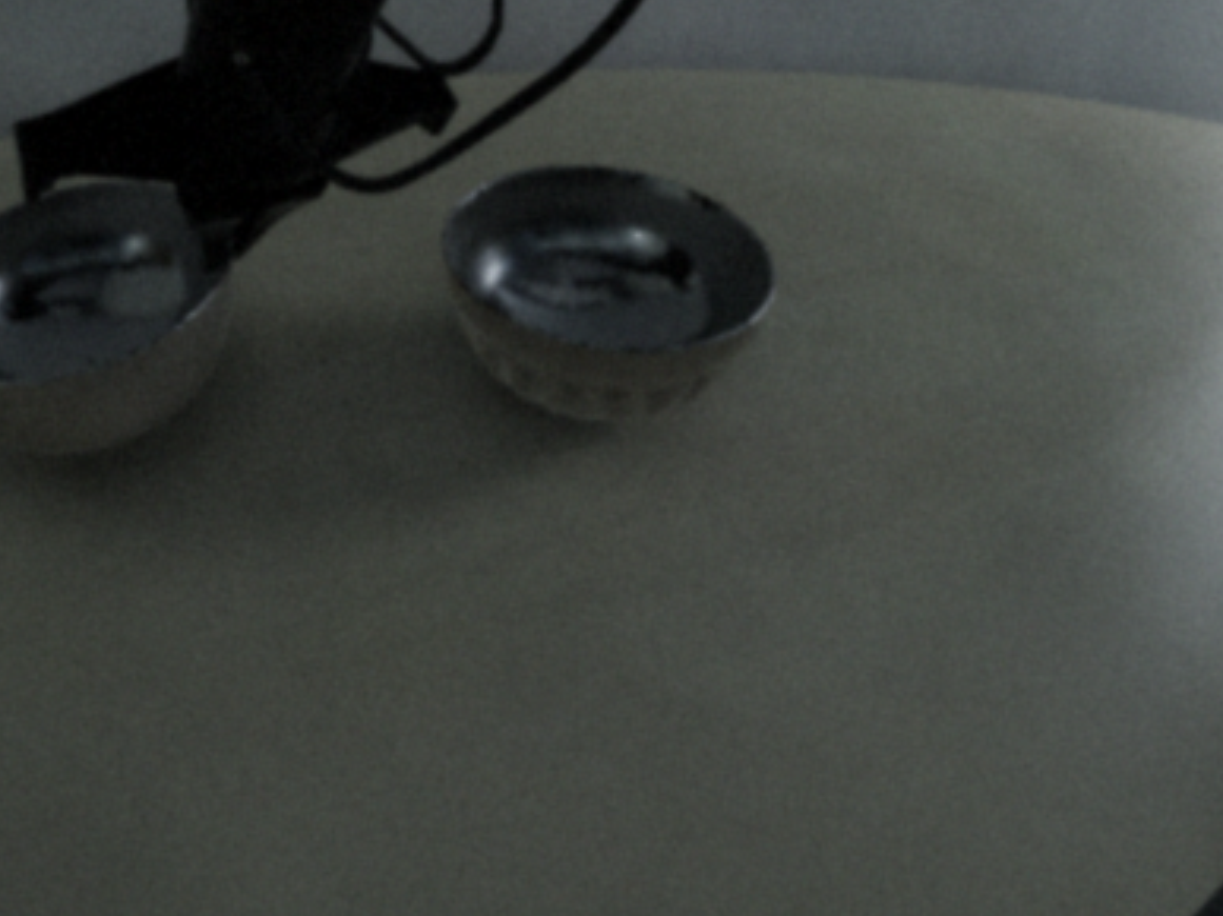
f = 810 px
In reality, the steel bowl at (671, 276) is 131 mm wide.
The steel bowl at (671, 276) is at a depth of 382 mm.
